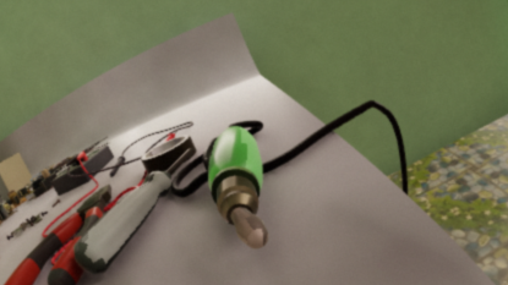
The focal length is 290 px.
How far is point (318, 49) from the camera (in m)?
1.093
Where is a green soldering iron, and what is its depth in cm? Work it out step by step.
Position in the image: (230, 168)
Endpoints: (210, 191), (261, 186)
Apparent size = √((261 - 210)² + (191 - 186)²) = 51 px
True size ≈ 2.6 cm
Depth = focal length × true size / apparent size = 290 × 2.6 / 51 = 14.8 cm
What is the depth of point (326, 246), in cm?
10.8
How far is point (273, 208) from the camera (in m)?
0.151
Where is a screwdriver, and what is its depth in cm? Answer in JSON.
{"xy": [98, 258], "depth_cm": 14.0}
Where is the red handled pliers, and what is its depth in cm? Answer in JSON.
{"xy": [67, 267], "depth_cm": 14.1}
